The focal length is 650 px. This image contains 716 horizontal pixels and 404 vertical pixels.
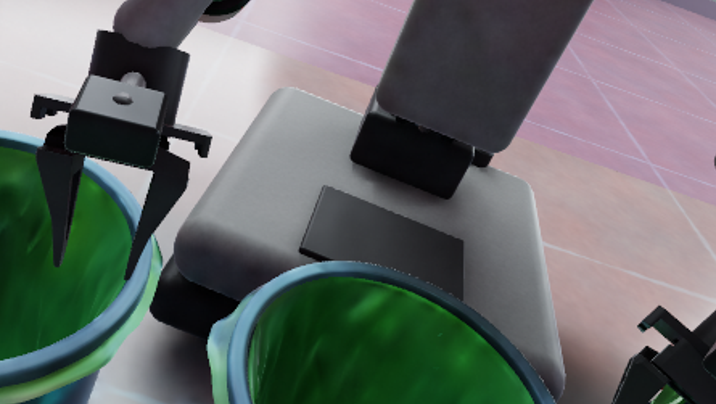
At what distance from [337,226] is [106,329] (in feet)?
1.289

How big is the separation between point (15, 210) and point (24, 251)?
40mm

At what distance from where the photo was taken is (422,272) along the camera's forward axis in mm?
776

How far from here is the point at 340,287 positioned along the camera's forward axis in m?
0.569

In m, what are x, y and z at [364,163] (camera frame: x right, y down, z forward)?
(0.009, -0.056, 0.934)

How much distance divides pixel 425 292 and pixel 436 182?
14.50 inches

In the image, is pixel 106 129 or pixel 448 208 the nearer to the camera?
pixel 106 129

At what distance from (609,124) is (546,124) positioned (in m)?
0.311

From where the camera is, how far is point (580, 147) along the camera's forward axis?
1845 millimetres

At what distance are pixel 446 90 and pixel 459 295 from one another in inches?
9.24

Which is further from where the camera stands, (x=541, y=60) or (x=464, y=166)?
(x=464, y=166)

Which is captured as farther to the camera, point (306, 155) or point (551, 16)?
point (306, 155)

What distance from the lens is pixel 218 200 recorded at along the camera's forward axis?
755 millimetres

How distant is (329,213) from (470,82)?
0.228m

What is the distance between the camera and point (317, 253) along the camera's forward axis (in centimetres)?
73.2

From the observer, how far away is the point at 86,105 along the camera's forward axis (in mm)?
284

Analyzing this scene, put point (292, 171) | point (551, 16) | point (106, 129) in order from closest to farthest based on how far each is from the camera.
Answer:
point (106, 129) < point (551, 16) < point (292, 171)

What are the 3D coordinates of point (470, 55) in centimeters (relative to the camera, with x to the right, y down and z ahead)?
(12.2, -16.0, 71.6)

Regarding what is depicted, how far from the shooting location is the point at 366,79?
1699 mm

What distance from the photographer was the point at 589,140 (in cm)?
191.3

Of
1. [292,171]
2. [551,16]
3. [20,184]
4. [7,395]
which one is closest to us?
[7,395]

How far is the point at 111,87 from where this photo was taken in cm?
30.5

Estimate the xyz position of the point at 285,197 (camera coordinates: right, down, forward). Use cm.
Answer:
(-9.1, -0.6, 80.8)
